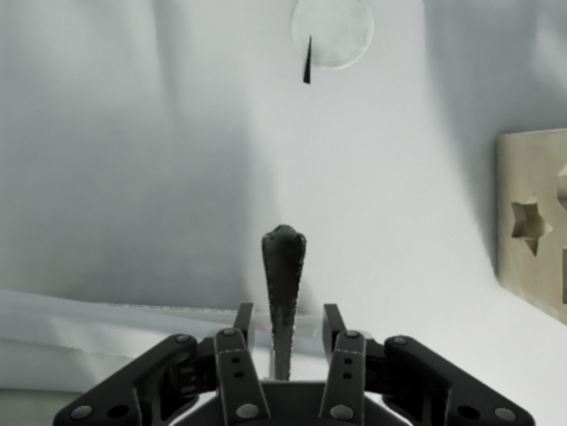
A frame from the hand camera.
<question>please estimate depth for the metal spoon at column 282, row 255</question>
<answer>about 0.213 meters</answer>
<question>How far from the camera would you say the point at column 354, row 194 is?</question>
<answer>about 0.336 meters</answer>
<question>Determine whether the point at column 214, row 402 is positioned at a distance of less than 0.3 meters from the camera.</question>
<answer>yes</answer>
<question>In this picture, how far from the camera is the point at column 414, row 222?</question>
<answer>about 0.340 meters</answer>
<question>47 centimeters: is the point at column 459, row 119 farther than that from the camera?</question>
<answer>no</answer>
